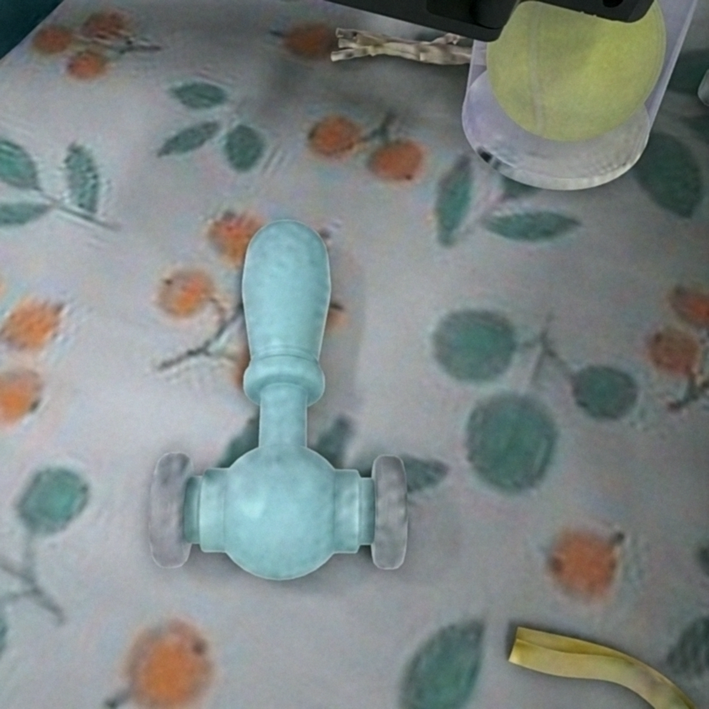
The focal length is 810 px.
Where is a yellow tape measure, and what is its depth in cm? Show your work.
Location: (572, 651)
Opposite edges: (514, 640), (685, 695)
Apparent size = √((685 - 514)² + (695 - 640)²) = 180 px
Physical size ≈ 4.8 cm
Distance = focal length · physical size / apparent size = 810 · 4.8 / 180 = 21.6 cm
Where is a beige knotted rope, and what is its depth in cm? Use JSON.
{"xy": [381, 41], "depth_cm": 36.8}
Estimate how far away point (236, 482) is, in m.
0.225
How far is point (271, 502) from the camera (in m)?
0.219
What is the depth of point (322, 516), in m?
0.222
